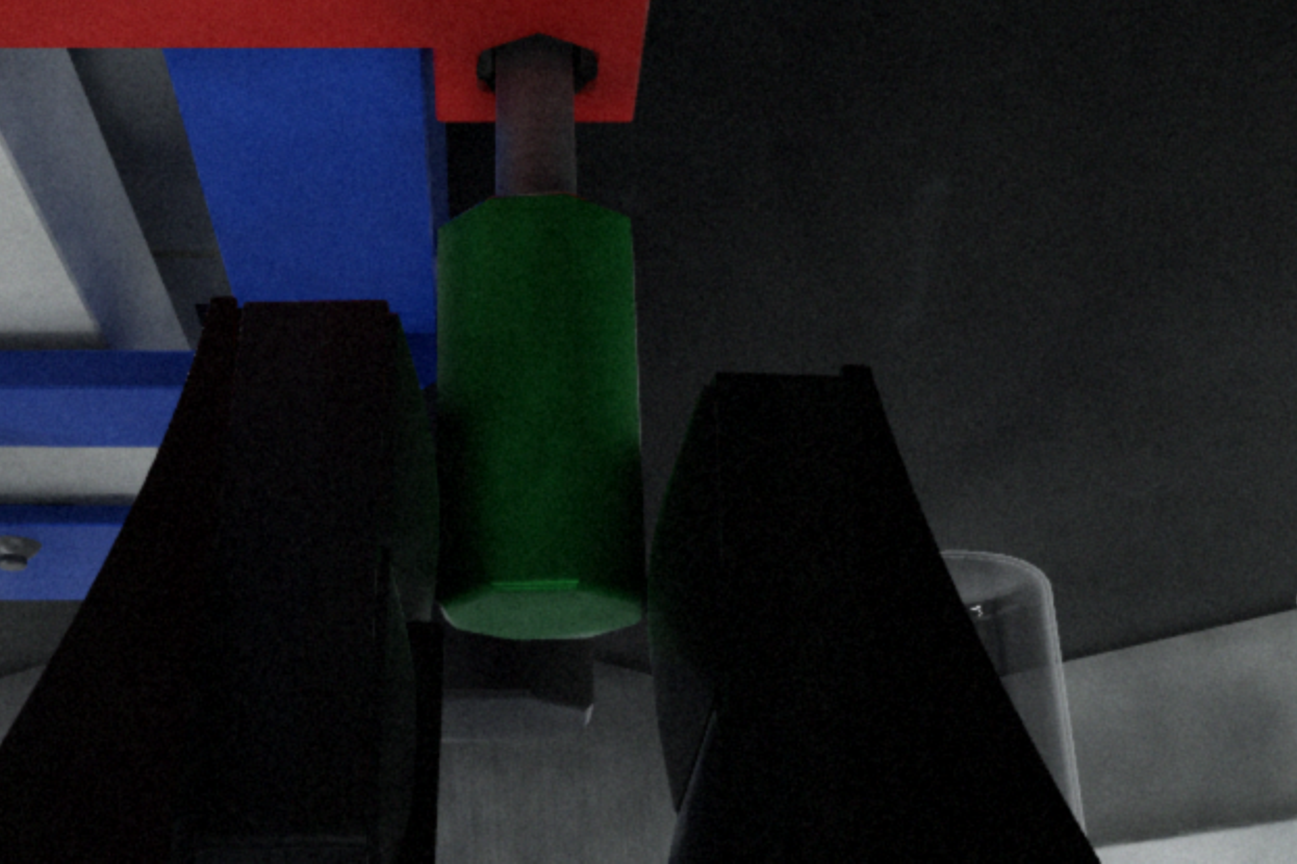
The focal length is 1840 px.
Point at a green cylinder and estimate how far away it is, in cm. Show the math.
Pixel: (536, 273)
Opposite edges: (437, 336), (636, 336)
Size in the image = 636 − 437 = 199 px
Actual size ≈ 1.4 cm
Distance = focal length × actual size / size in the image = 1840 × 1.4 / 199 = 12.9 cm
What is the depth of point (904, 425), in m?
0.34
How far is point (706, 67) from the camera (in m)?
0.23
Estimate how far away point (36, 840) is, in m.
0.09
